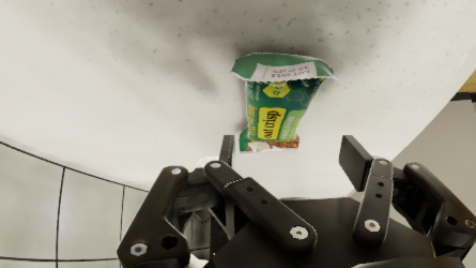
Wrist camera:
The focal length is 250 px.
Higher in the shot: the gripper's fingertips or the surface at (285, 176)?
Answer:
The gripper's fingertips.
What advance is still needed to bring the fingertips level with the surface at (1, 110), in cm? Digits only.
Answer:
2.1
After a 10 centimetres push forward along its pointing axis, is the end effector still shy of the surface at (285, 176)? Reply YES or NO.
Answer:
YES.
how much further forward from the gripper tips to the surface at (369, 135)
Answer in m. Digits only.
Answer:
0.084
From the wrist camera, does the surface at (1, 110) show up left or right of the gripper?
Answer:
left
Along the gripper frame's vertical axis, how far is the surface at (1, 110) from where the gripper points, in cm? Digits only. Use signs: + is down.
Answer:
-2.5
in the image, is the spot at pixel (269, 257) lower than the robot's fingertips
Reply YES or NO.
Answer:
YES.
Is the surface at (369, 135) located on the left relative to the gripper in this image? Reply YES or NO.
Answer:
NO.
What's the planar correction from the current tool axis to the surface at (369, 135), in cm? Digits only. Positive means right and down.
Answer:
11.4, 2.9
